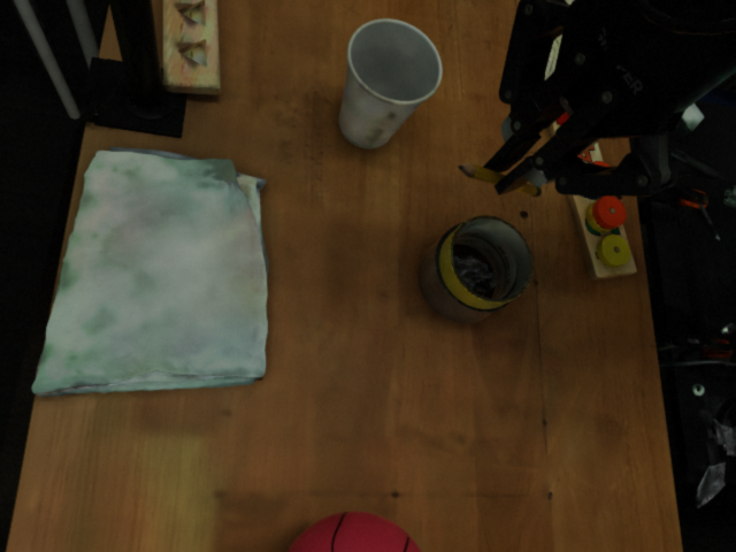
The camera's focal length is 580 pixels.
> I'm trying to tell which is farther from the camera, the wooden board at 184,23 or the yellow pencil at 478,170.
[1] the wooden board
[2] the yellow pencil
1
> Using depth, how far is the yellow ring at 616,260 from pixel 513,378?
[1] 13.6 inches
[2] 26.9 inches
[3] 6.9 inches
[4] 3.5 inches
3
> Find the distance between the white cup at 397,79 and the camera.
[1] 22.9 inches
[2] 45.4 inches
1
> How far is the white cup at 397,79 from the yellow tape roll at 487,224?
[1] 6.9 inches
[2] 11.2 inches
1
> the yellow ring at 616,260 or pixel 427,533 nearer to camera
[1] the yellow ring at 616,260
[2] pixel 427,533
2
> Could you work out the distance between the wooden board at 184,23 and the yellow pencil at 478,170?
[1] 6.4 inches
[2] 15.2 inches
[3] 9.8 inches
[4] 4.1 inches
2
> Is pixel 469,75 nearer to the point the photo was taken from than the yellow tape roll at 487,224?
[1] No
[2] Yes
1
> How far from the camera would you say the white folded cloth at 122,288 is?
[1] 19.1 inches
[2] 12.5 inches
1
